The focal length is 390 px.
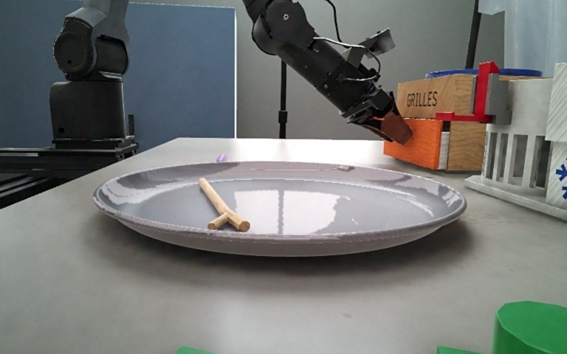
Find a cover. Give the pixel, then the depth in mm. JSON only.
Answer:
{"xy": [458, 71], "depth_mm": 507}

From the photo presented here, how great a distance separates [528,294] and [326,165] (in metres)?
0.262

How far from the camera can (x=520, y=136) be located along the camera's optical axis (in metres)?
0.414

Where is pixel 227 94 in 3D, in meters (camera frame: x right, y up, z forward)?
(-0.217, 0.319, 1.483)

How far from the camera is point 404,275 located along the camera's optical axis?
17.9cm

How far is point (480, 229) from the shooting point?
253 millimetres

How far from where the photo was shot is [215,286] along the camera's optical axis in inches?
6.42

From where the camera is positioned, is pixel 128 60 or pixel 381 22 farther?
pixel 381 22

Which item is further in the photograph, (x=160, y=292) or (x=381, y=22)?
(x=381, y=22)

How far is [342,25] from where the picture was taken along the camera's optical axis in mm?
1719

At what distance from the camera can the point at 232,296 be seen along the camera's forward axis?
15.5 centimetres

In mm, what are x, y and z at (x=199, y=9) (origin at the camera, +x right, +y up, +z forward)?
(-308, 618, 1422)

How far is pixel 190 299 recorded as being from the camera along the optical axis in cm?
15.1

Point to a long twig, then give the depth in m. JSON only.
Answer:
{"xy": [243, 223], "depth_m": 0.225}

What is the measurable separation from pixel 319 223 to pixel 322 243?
0.082m

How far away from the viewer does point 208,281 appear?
0.168 m

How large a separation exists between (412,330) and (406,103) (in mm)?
518

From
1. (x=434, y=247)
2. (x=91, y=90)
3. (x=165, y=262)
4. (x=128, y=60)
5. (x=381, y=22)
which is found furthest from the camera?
(x=381, y=22)

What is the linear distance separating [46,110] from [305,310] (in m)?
1.590
